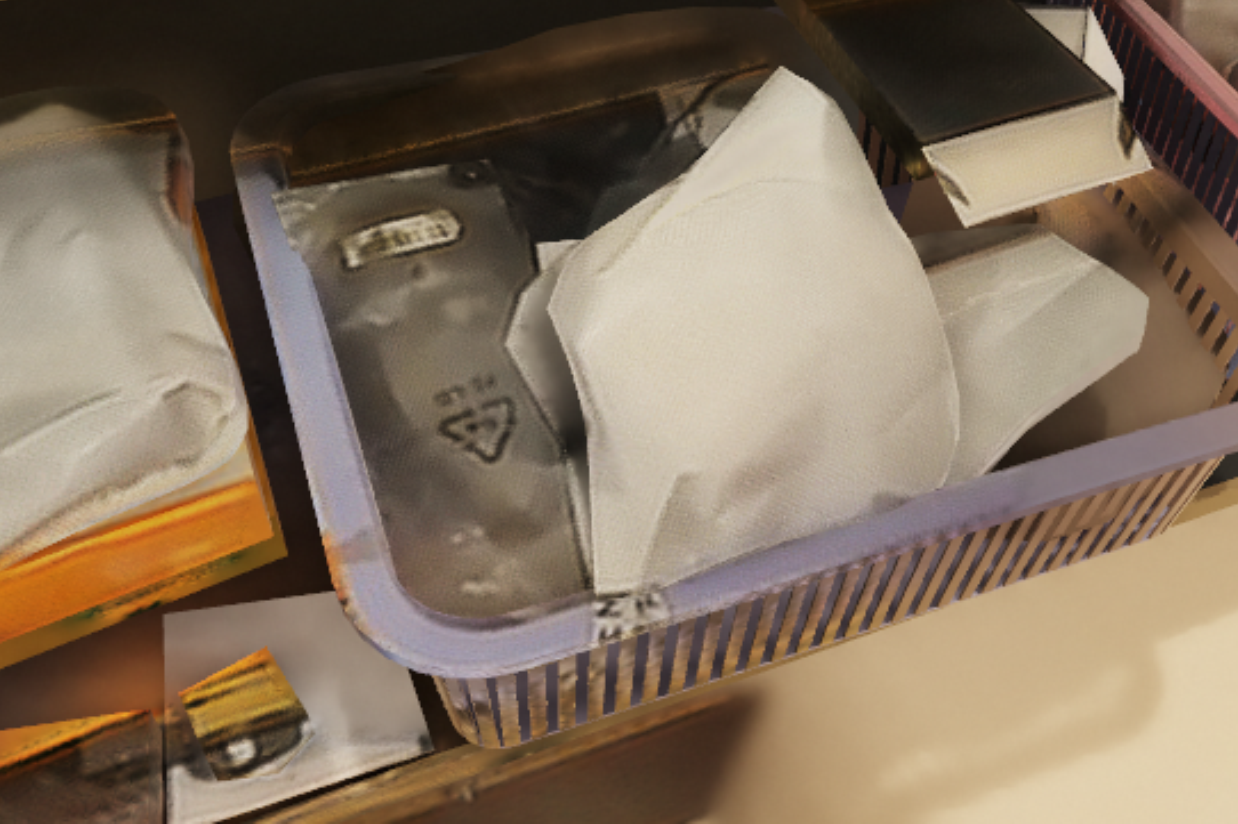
The white bag at (757,414) measures 13.6 cm across.
Looking through the camera, the white bag at (757,414) is about 42.6 cm away.
From where the picture was taken, the lilac plastic basket at (485,695) is about 45.7 cm away.
The distance from the camera to the orange box at (78,571) is 47.4 cm.
The estimated distance from the orange box at (78,571) to the lilac plastic basket at (485,695) is 15.6 cm.
